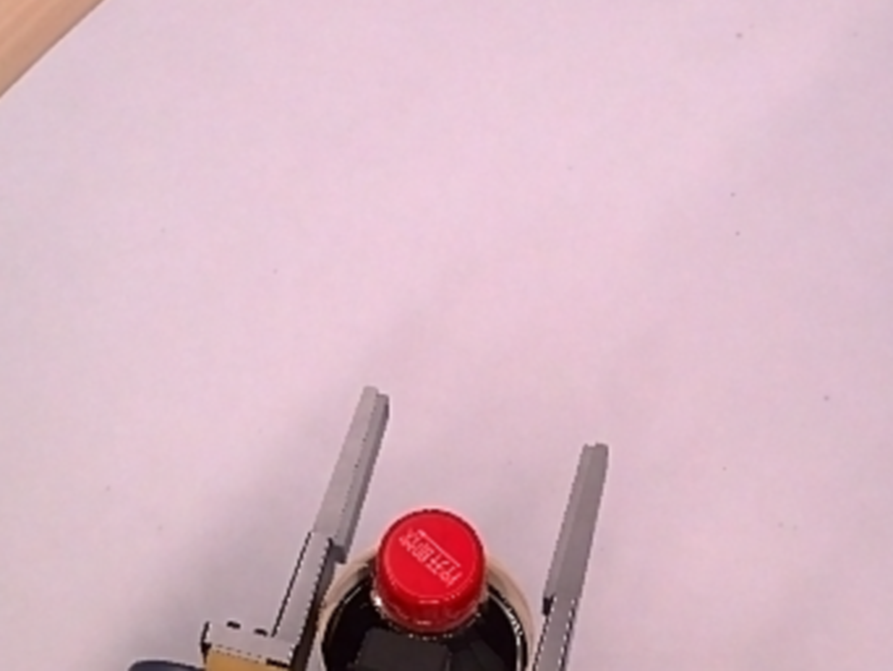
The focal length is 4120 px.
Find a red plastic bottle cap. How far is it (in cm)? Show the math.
Location: (445, 580)
Edges: (430, 509), (430, 621)
Size in the image = 621 - 509 = 112 px
True size ≈ 3.1 cm
Depth = focal length · true size / size in the image = 4120 · 3.1 / 112 = 114.0 cm
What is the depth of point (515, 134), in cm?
137.9
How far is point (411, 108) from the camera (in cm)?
138.2
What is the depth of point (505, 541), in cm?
131.5
